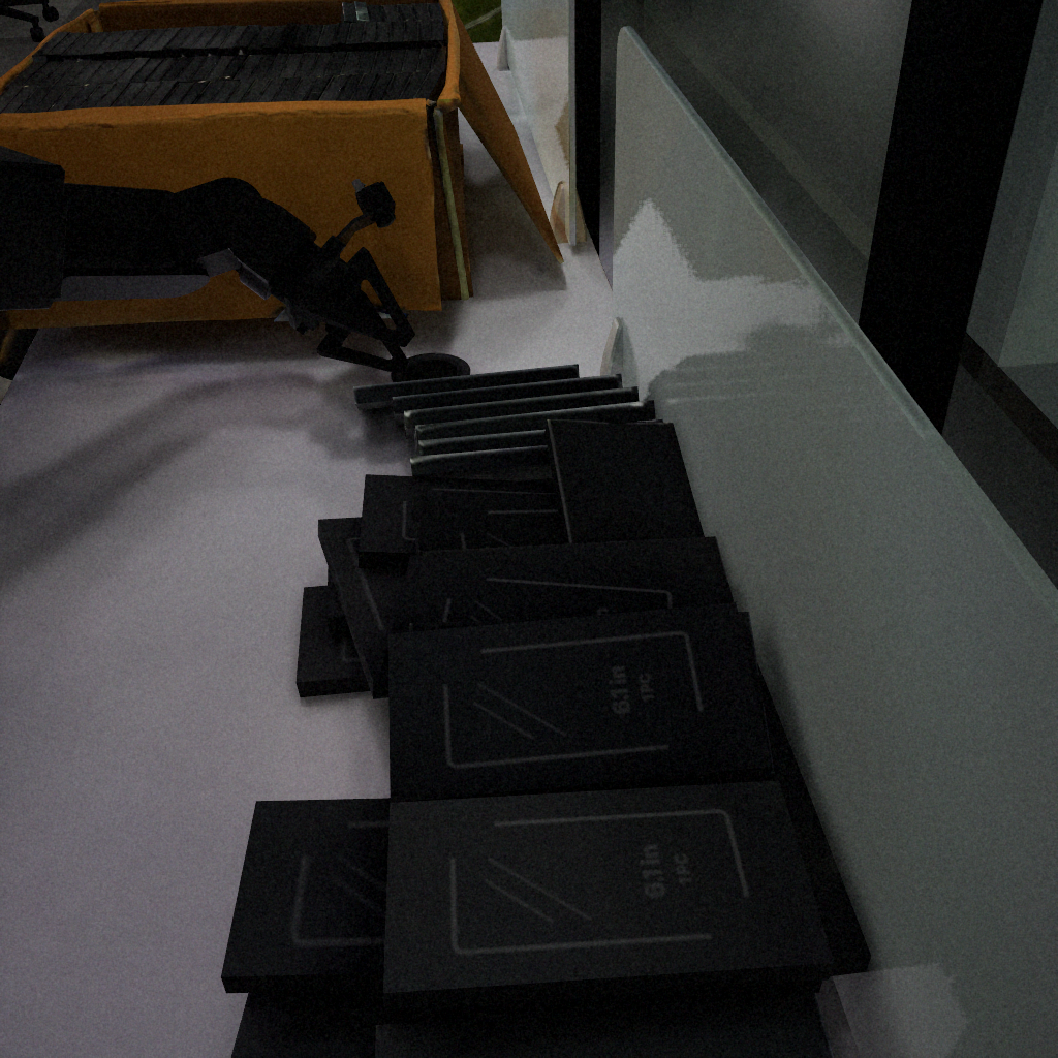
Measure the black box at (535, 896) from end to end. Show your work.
Actual size: about 18.3 cm
Endpoints: (386, 906), (808, 878)
Size in the image = sqrt((808 - 386)^2 + (906 - 878)^2) = 423 px
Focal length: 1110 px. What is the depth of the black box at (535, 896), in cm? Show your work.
Distance from the camera = focal length * actual size / size in the image = 1110 * 18.3 / 423 = 48.0 cm
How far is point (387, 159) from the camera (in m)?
1.016
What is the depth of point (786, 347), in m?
0.527
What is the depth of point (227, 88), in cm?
108.5
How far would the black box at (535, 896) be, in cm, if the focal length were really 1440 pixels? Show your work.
Distance from the camera = focal length * actual size / size in the image = 1440 * 18.3 / 423 = 62.3 cm
